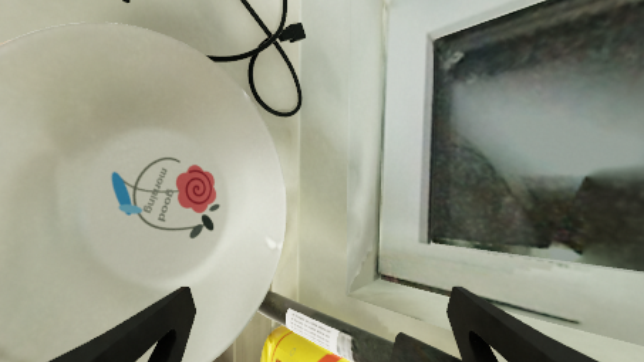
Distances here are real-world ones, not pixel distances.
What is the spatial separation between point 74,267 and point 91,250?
0.034 ft

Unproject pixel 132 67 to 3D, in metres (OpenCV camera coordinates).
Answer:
(-0.105, -0.061, 0.144)

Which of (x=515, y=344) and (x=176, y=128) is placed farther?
(x=176, y=128)

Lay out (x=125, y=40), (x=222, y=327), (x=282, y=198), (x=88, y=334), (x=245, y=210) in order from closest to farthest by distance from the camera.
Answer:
(x=88, y=334)
(x=125, y=40)
(x=222, y=327)
(x=245, y=210)
(x=282, y=198)

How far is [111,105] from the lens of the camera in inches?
5.48

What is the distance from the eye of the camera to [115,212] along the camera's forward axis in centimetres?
13.7

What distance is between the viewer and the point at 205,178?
194 mm

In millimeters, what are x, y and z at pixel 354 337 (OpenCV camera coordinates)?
(31, 159, 260)

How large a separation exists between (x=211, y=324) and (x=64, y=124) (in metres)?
0.139

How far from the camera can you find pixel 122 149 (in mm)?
145

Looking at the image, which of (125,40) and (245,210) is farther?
(245,210)

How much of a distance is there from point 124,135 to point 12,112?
5.0cm

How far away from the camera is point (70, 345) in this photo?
103mm

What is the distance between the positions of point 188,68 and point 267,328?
38.4cm

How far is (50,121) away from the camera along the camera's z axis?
0.369ft

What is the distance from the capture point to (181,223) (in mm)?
172

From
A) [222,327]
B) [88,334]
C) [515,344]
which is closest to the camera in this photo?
[515,344]

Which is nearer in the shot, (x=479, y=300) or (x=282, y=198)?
(x=479, y=300)

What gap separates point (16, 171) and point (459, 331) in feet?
0.594

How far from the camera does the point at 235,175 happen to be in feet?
0.719

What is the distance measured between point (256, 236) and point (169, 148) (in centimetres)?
9.7

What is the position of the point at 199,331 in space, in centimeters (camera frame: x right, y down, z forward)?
(-7.9, 9.7, 15.9)

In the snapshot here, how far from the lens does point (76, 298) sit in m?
0.113
